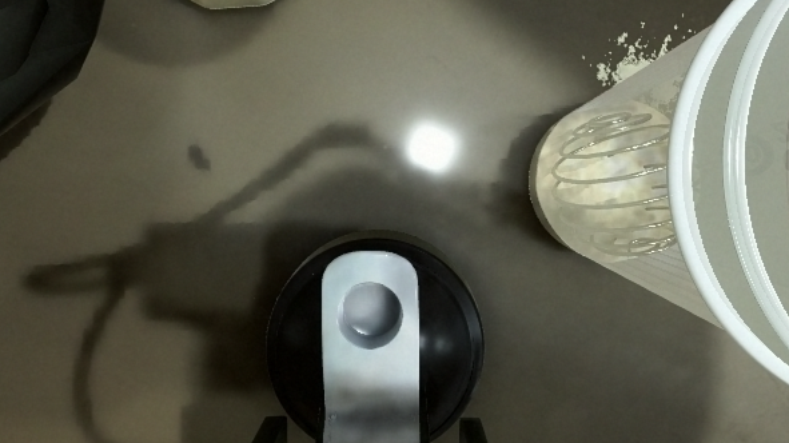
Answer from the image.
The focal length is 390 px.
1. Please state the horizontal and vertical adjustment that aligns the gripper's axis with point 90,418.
left: 13.6 centimeters, down: 1.9 centimeters
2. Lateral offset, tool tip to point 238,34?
left: 6.7 centimeters
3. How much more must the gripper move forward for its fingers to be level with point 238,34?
about 4.3 centimeters
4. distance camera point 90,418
about 18.4 centimeters
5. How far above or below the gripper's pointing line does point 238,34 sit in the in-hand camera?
up: 16.2 centimeters
